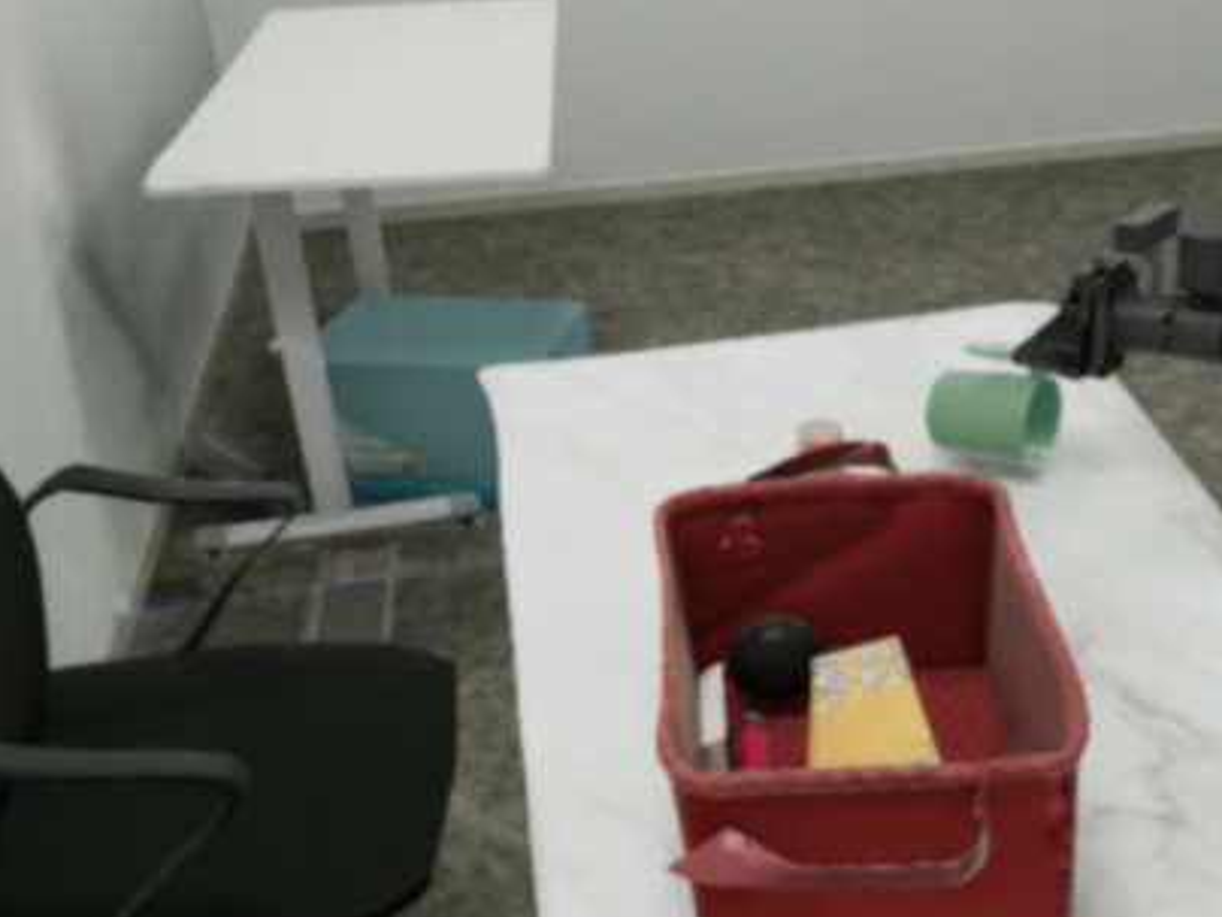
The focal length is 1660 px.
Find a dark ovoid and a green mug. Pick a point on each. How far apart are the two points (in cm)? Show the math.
Dark ovoid: at (787, 643), depth ~ 125.8 cm
Green mug: at (1005, 410), depth ~ 156.4 cm
Offset across the image ~ 30.1 cm
Depth offset = 156.4 - 125.8 = 30.6 cm
Straight-line distance = sqrt(offset across the image**2 + depth offset**2) = sqrt(30.1**2 + 30.6**2) = 42.9 cm
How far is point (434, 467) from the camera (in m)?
3.109
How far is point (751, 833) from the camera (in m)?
0.977
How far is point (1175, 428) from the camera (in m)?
3.300
